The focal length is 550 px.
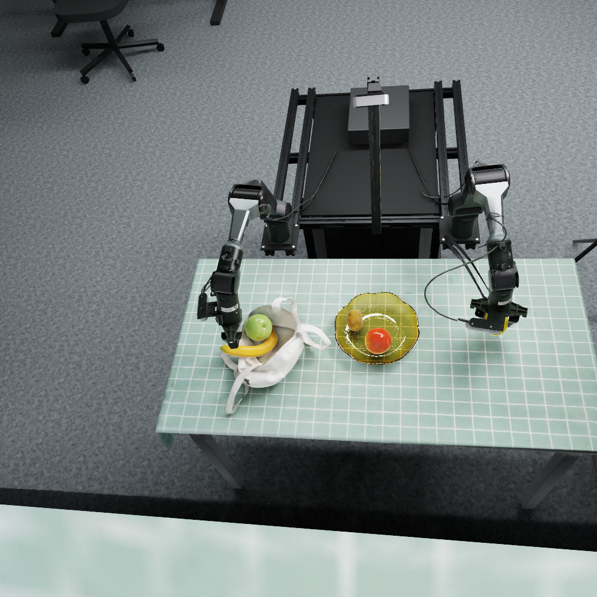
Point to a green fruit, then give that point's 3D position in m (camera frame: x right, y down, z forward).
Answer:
(261, 332), at (-0.107, 0.098, 1.616)

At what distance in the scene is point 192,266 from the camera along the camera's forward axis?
2.870 m

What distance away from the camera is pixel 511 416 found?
4.781 ft

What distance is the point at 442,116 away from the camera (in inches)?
83.93

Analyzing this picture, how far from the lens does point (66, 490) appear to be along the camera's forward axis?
2285 mm

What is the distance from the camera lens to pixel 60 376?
8.522 feet

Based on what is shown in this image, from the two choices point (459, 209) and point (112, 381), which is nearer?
point (459, 209)

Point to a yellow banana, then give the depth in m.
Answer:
[242,352], 1.601 m

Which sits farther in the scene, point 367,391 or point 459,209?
point 459,209

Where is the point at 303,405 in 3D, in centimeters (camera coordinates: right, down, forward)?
(1.3, 29.9, 155.3)

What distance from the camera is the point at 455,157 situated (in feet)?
6.804

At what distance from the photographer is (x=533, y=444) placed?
1407 mm

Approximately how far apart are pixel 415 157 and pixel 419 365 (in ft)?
2.851

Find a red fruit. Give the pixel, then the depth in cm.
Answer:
(382,342), 155.0 cm

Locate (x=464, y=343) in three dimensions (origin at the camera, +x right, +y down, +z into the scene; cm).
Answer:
(47.6, 13.0, 159.3)

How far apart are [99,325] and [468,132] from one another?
226.4 centimetres

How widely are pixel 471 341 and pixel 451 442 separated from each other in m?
0.312

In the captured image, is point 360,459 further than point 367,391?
Yes

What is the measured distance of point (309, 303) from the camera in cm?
174.1

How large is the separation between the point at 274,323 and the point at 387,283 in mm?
378
